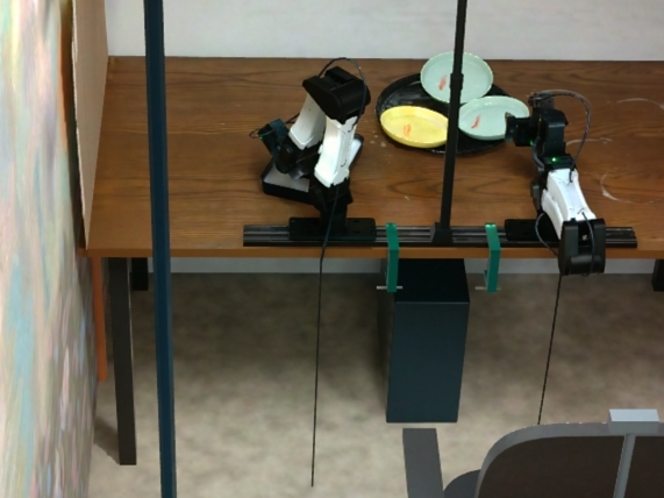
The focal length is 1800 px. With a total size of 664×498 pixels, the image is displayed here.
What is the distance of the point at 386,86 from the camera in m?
4.648

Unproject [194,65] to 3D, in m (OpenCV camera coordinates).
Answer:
(-0.357, -0.477, 4.694)

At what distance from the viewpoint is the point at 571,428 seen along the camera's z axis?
3159mm

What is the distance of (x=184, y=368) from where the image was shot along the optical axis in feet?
16.009

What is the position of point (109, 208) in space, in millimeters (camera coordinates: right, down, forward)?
(-518, -94, 4209)

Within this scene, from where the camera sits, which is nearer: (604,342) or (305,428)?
(305,428)

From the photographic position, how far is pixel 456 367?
4620 mm

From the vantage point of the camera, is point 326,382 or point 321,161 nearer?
point 321,161

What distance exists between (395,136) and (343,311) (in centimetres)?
83.3

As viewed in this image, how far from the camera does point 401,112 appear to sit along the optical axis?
14.853ft

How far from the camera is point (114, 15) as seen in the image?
4.643m

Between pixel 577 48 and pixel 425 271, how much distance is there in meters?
0.740

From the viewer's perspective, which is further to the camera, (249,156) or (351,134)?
(249,156)

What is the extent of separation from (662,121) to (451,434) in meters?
0.975

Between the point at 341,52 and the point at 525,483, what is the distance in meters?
1.787

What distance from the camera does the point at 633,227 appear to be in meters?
4.193

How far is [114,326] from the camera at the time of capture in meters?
4.294
